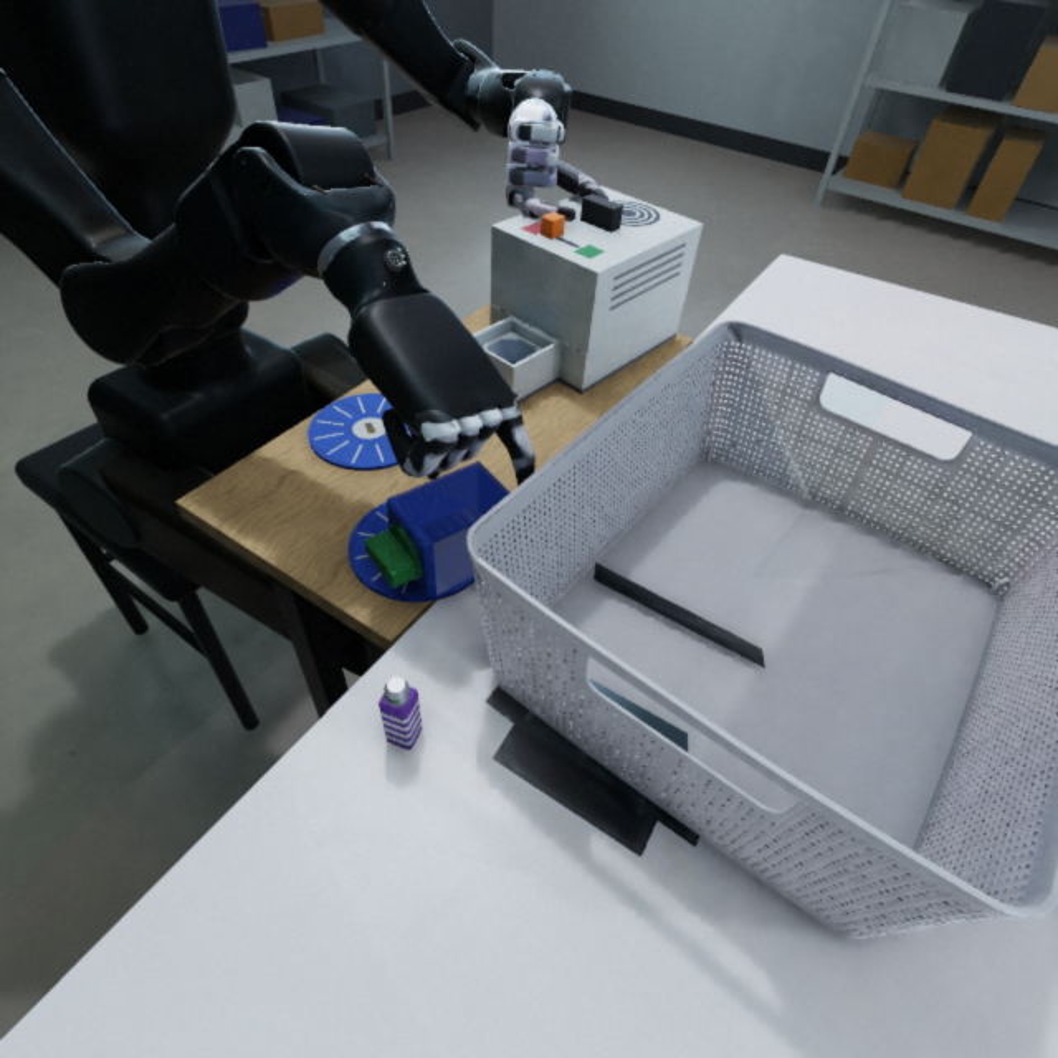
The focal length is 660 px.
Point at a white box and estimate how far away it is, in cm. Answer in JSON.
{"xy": [630, 268], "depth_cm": 62.1}
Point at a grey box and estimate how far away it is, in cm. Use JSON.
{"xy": [539, 362], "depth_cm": 65.0}
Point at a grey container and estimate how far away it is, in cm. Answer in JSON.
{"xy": [928, 668], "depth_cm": 45.6}
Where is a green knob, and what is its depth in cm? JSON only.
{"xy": [381, 551], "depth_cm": 46.6}
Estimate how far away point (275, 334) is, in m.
2.141
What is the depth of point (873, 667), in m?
0.456
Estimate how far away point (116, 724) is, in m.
1.199
